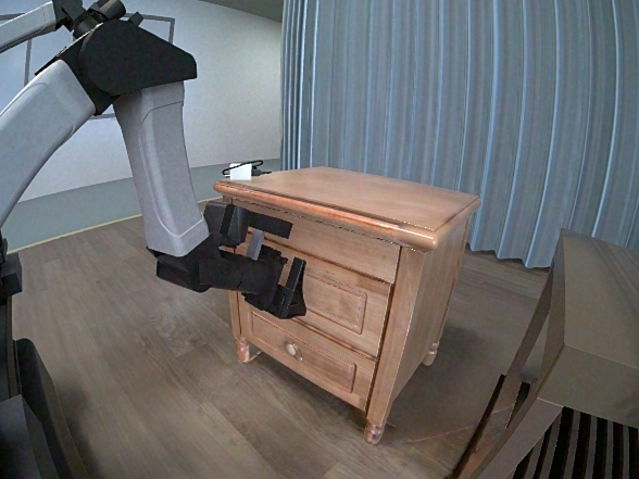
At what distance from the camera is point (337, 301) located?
54.7 cm

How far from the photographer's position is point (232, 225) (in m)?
0.41

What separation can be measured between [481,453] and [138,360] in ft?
3.17

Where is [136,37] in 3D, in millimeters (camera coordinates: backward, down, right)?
(-181, -162, -146)

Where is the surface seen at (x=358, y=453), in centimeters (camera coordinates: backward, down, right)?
(-57.9, 48.1, 8.7)

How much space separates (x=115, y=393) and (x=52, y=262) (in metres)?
1.19

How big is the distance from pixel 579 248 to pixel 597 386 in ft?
1.31

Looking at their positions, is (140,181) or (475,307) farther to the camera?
(475,307)

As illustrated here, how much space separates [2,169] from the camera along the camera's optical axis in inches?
4.90

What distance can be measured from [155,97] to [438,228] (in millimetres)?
386

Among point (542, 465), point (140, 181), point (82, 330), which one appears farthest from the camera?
point (82, 330)

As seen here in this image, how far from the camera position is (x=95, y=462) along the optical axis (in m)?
0.44

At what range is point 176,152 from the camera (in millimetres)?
287

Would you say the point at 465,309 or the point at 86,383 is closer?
the point at 86,383

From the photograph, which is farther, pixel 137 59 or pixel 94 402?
pixel 94 402

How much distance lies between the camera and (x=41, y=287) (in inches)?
41.57

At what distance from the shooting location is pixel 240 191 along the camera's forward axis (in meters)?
0.62

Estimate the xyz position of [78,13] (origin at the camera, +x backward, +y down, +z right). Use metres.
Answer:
(-0.366, -0.453, -0.478)

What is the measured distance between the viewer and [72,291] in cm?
107.1

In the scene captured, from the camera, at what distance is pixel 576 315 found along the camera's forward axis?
0.25 metres

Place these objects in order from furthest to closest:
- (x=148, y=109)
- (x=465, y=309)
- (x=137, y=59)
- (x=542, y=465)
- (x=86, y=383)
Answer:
(x=465, y=309), (x=86, y=383), (x=542, y=465), (x=148, y=109), (x=137, y=59)

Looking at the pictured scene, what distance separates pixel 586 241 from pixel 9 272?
1.23 metres

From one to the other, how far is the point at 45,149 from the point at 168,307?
1045mm
